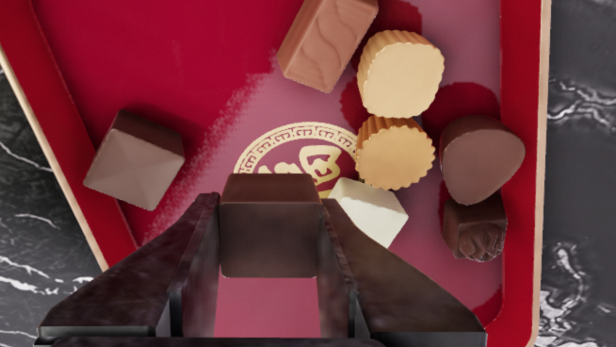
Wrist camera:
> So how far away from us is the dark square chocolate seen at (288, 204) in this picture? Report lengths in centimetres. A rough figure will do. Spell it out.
nineteen centimetres
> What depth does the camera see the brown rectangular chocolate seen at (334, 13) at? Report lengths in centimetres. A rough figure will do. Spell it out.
twenty-two centimetres
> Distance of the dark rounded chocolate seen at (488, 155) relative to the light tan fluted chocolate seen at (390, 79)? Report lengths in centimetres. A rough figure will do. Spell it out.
five centimetres
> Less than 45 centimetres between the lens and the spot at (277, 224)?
yes
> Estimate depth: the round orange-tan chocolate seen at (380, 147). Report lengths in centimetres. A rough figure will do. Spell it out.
twenty-five centimetres
